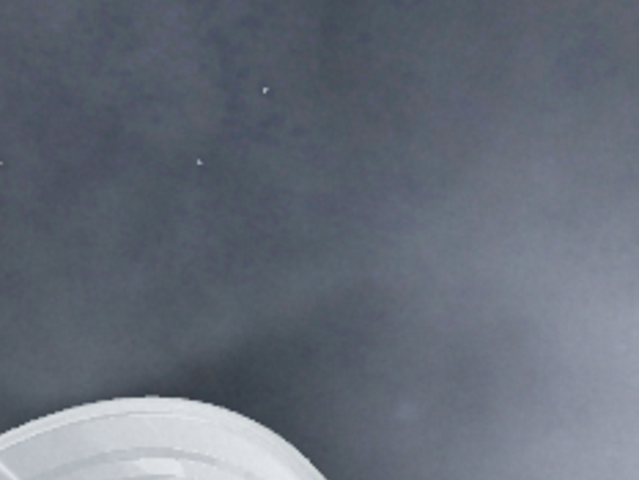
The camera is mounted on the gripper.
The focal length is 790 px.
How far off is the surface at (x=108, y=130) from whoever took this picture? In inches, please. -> 4.3
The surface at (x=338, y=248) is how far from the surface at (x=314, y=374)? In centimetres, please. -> 2.2
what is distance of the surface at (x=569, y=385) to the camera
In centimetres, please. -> 12.0
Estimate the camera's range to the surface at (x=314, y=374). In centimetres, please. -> 12.4
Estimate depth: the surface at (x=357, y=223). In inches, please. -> 4.4
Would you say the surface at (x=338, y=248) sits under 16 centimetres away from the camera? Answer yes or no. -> yes
